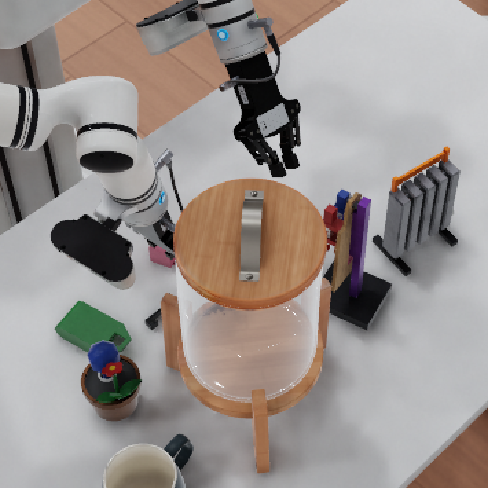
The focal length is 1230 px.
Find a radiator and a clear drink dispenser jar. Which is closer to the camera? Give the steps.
Radiator: at (425, 215), depth: about 155.8 cm
Clear drink dispenser jar: at (209, 337), depth: about 125.6 cm
Compare the depths: 125.6 < 155.8
Answer: clear drink dispenser jar
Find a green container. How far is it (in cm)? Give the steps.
Pixel: (77, 326)
Opposite edges: (84, 350), (104, 313)
Size in the image = sqrt((104 - 84)^2 + (350 - 313)^2) = 42 px
Actual size: about 5.0 cm
Depth = focal length * actual size / size in the image = 1230 * 5.0 / 42 = 146.4 cm
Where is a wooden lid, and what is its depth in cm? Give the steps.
Pixel: (267, 230)
Opposite edges: (173, 244), (326, 244)
Size in the image = 326 - 173 = 153 px
Actual size: about 15.1 cm
Depth = focal length * actual size / size in the image = 1230 * 15.1 / 153 = 121.4 cm
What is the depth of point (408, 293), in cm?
158.2
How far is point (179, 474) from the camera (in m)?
1.327
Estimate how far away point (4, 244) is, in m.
1.576
